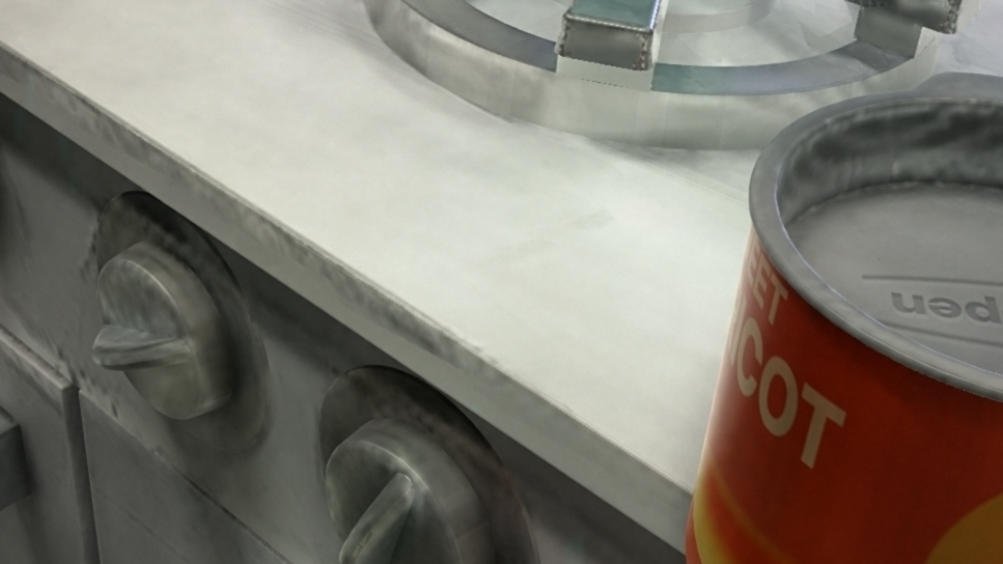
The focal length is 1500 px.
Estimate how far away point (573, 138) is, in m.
0.30
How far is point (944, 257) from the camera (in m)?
0.19
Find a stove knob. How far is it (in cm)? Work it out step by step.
Position in the image: (157, 306)
Opposite edges: (108, 261), (208, 412)
Apparent span = √((208 − 108)² + (412 − 261)²) = 181 px
Actual span ≈ 3.7 cm
Distance = focal length × actual span ÷ apparent span = 1500 × 3.7 ÷ 181 = 30.7 cm
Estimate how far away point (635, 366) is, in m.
0.24
